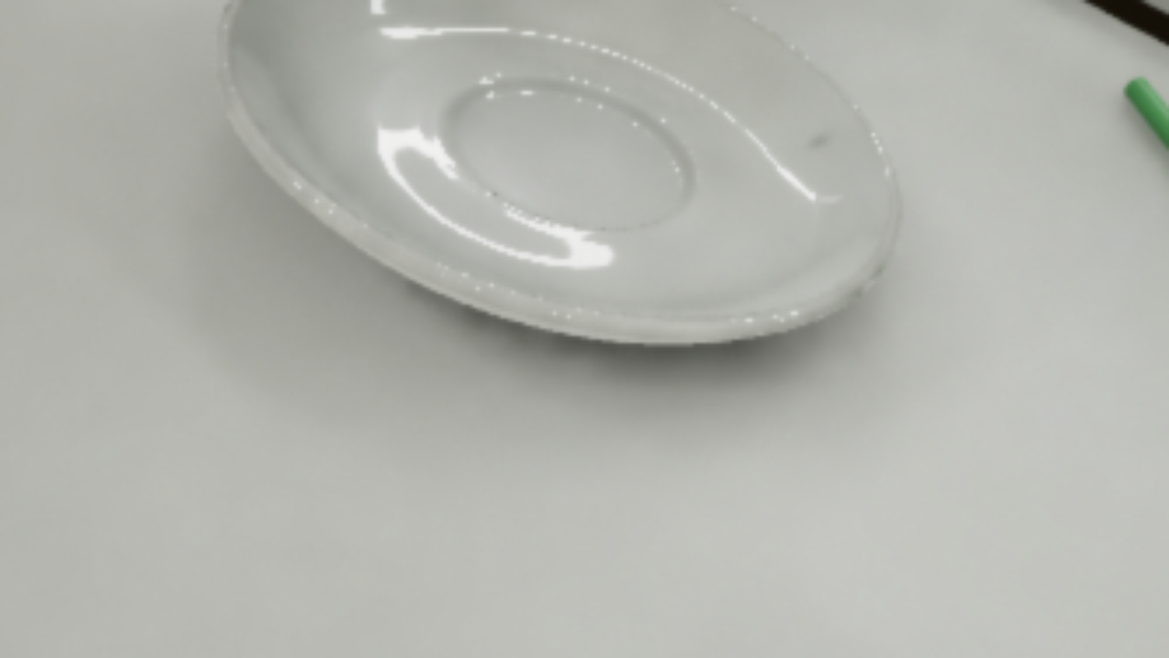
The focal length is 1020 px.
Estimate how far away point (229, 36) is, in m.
0.190
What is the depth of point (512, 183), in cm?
21.1
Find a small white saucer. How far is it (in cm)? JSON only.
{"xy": [572, 96], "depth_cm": 24.0}
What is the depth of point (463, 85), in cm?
22.6
